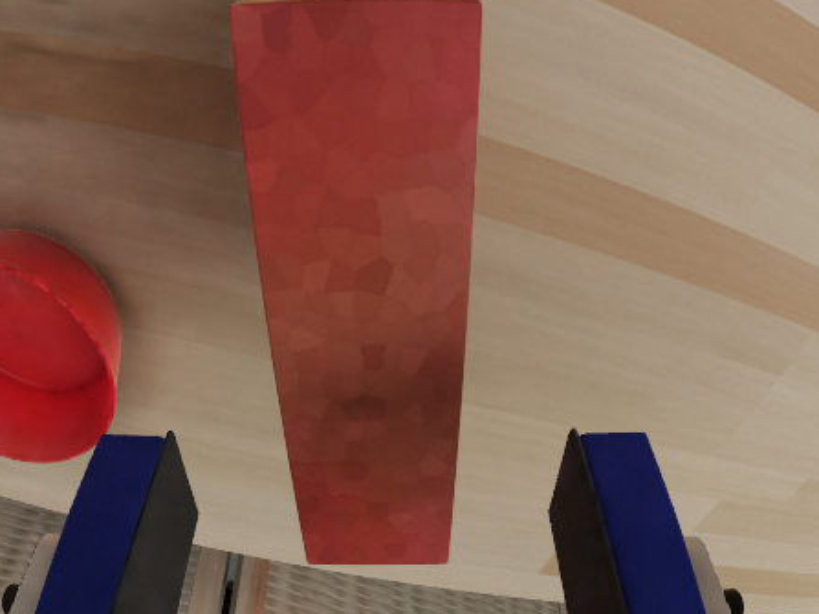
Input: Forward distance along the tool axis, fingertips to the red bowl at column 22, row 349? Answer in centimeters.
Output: 18.3 centimeters in the pointing direction.
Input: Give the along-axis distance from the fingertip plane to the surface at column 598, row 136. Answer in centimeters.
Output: Roughly 18.8 centimeters.
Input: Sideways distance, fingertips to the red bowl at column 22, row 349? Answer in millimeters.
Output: I'd say 186 millimeters left.
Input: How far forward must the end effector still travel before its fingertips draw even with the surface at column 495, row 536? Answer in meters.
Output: Estimated 0.188 meters.
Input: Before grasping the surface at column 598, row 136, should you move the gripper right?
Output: Yes.
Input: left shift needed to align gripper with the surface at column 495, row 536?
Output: No.
